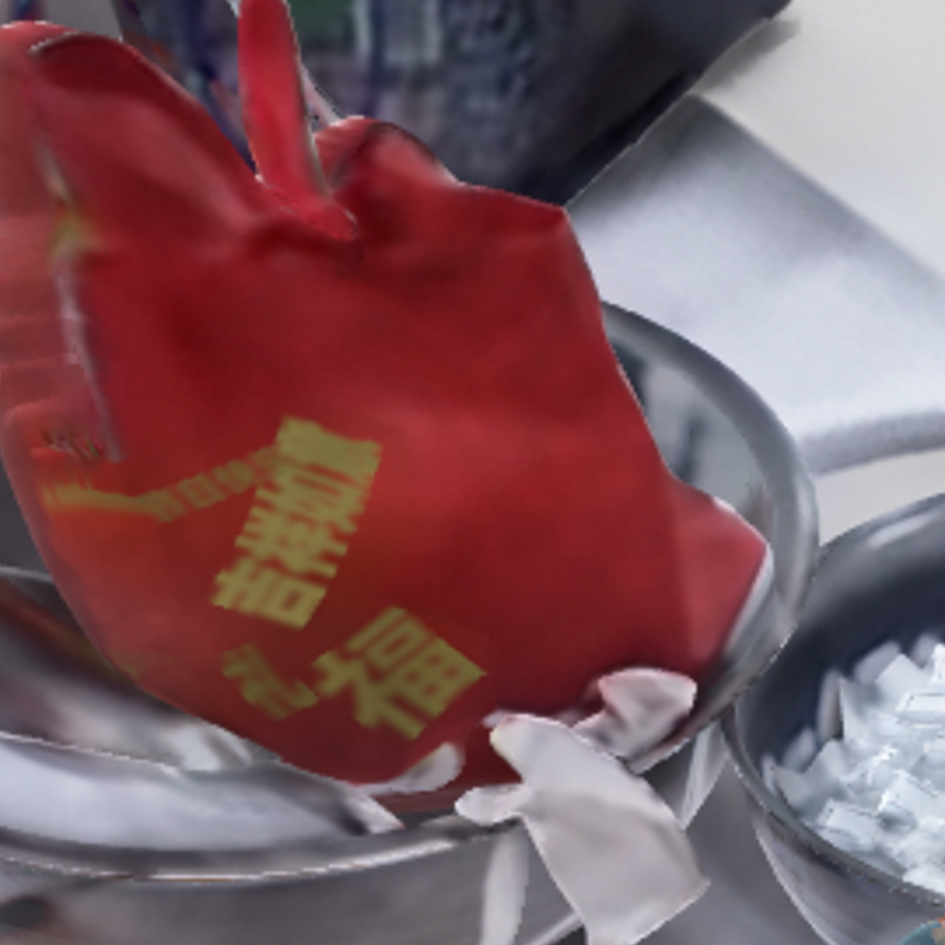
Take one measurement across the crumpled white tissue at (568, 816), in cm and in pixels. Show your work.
Actual span ≈ 8.2 cm
Endpoints: (497, 725), (655, 927)
Span in pixels = sqrt((655 - 497)^2 + (927 - 725)^2) = 256 px
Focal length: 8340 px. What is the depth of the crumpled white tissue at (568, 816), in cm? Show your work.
Distance from the camera = focal length * actual span / span in pixels = 8340 * 8.2 / 256 = 267.1 cm
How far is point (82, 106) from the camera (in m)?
2.657
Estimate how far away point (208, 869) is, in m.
2.625
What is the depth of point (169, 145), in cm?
264.7
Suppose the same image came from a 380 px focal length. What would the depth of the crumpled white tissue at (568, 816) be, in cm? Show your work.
Distance from the camera = focal length * actual span / span in pixels = 380 * 8.2 / 256 = 12.2 cm
